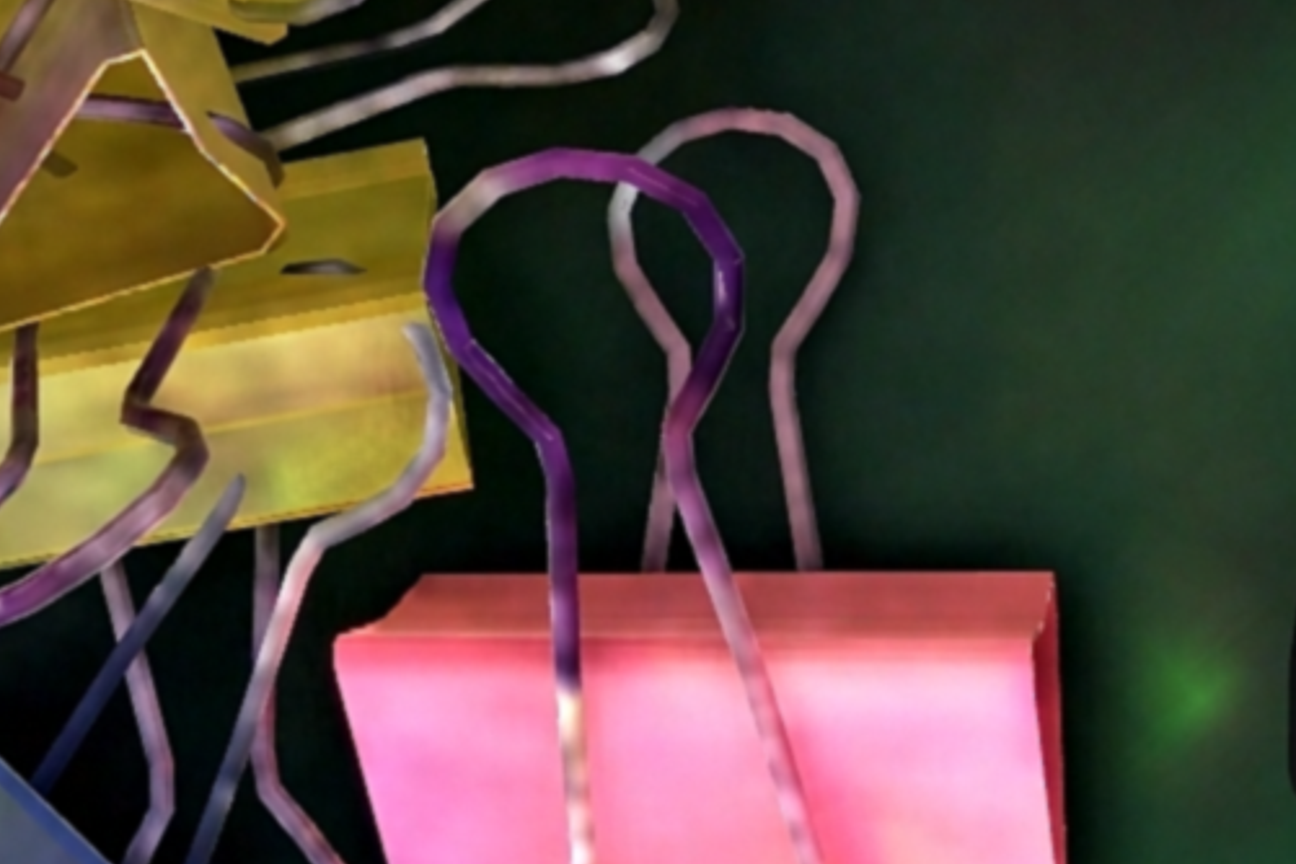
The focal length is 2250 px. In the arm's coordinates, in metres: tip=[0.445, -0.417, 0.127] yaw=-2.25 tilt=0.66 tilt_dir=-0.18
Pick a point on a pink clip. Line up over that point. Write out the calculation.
Pink clip: at (596, 774)
Spot straight below the gripper: (820, 627)
Offset right in the image: about -0.014 m
Offset up in the image: about -0.008 m
Image right, in the arm's axes = (cos(yaw), sin(yaw)) = (cos(-2.25), sin(-2.25)) = (-0.628, -0.778)
Image up, in the arm's axes = (-sin(yaw), cos(yaw)) = (0.778, -0.628)
Move = offset right * image right + offset up * image up = -0.014 * (-0.628, -0.778) + (-0.008) * (0.778, -0.628) = (0.003, 0.016) m
New position = tip + move = (0.445, -0.417) + (0.003, 0.016) = (0.448, -0.401) m
Length of the move = sqrt(0.003^2 + 0.016^2) = 0.016 m
Lined up before moving (within 0.02 m)? 0.016 < 0.02, so yes
